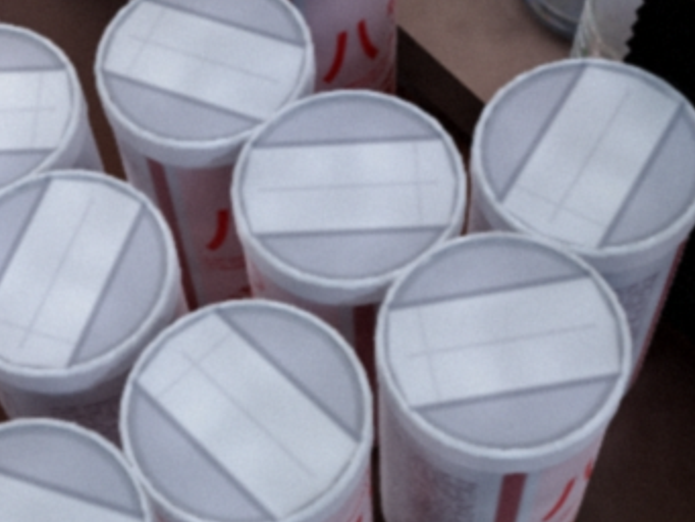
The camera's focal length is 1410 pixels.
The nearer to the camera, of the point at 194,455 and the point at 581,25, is the point at 194,455.
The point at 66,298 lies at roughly 0.382 m from the camera.
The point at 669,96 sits 0.409 m from the camera.
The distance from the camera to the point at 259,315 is 0.378 m.
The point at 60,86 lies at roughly 0.417 m from the camera.
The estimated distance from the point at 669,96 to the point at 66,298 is 0.179 m.
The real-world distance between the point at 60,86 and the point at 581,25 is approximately 0.214 m.
